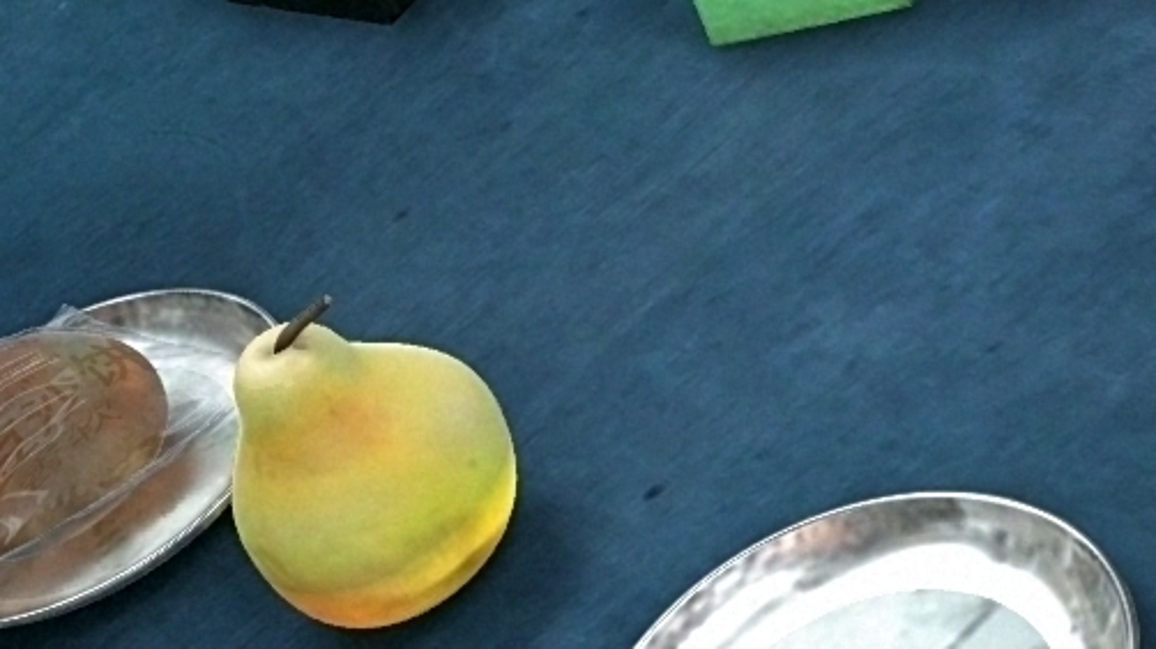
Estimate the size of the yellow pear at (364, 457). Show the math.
Real size ≈ 7.3 cm
Endpoints: (293, 605), (419, 347)
Size in the image = sqrt((419 - 293)^2 + (605 - 347)^2) = 287 px
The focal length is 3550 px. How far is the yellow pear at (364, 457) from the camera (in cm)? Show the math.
Distance = focal length * real size / size in the image = 3550 * 7.3 / 287 = 90.3 cm
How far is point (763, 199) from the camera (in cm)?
103.7
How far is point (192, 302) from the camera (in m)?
1.071
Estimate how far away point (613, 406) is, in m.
0.981
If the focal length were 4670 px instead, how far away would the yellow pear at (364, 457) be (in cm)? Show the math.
Distance = focal length * real size / size in the image = 4670 * 7.3 / 287 = 118.8 cm
